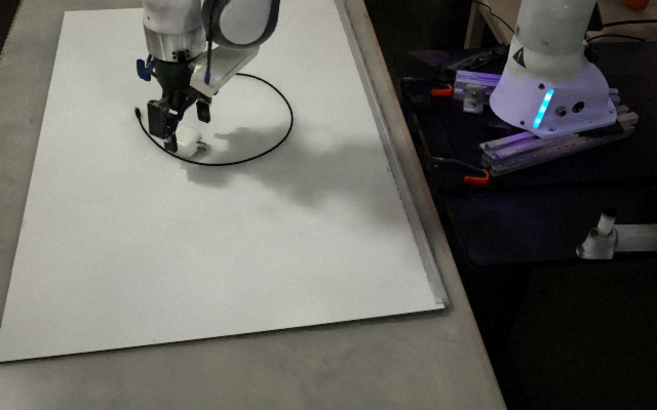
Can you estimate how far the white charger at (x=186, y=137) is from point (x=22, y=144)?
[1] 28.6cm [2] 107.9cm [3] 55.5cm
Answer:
1
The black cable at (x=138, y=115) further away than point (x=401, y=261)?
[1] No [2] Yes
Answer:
2
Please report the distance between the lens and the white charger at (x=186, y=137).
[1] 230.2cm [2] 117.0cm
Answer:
2
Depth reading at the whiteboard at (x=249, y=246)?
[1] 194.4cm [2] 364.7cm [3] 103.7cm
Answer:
3
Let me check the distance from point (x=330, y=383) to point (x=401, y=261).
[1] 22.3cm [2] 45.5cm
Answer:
1
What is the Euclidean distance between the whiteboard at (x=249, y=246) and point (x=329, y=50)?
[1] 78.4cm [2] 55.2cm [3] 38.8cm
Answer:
2
